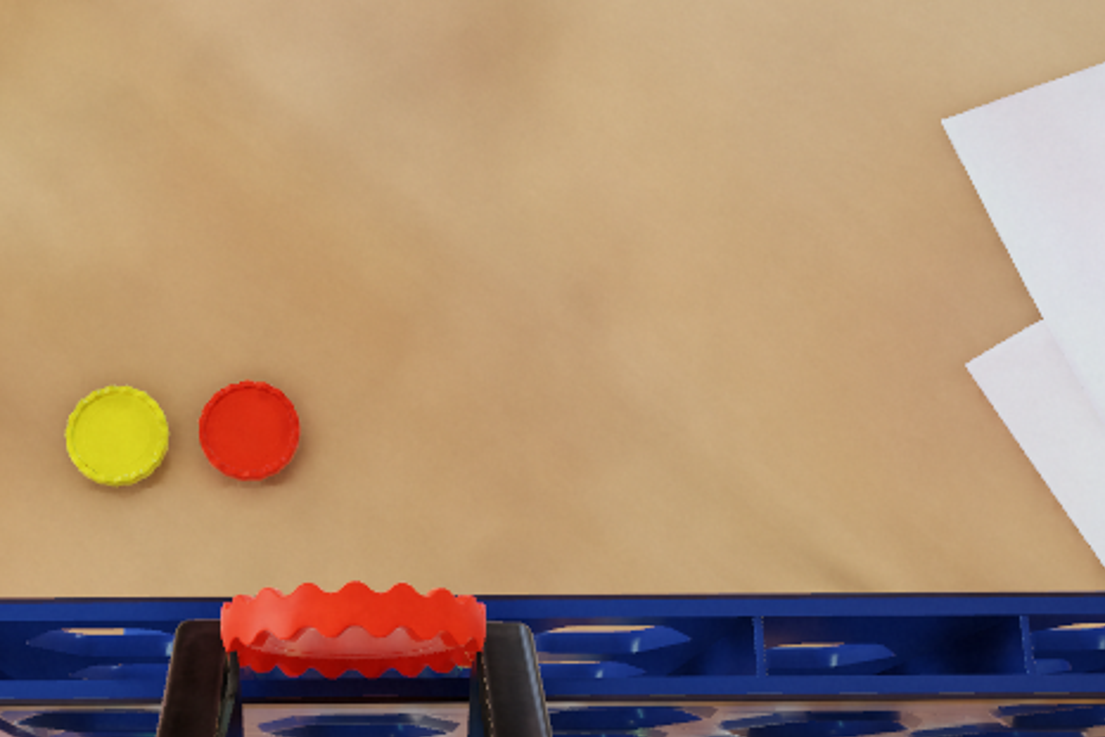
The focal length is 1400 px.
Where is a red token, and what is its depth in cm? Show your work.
Location: (349, 617)
Edge pixels: (220, 629), (485, 629)
Span in the image = 485 - 220 = 265 px
True span: about 3.1 cm
Depth = focal length * true span / span in the image = 1400 * 3.1 / 265 = 16.4 cm
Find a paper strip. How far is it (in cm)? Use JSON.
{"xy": [1046, 404], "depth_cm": 44.5}
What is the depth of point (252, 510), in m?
0.439
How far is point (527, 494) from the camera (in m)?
0.440
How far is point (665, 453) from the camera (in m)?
0.443
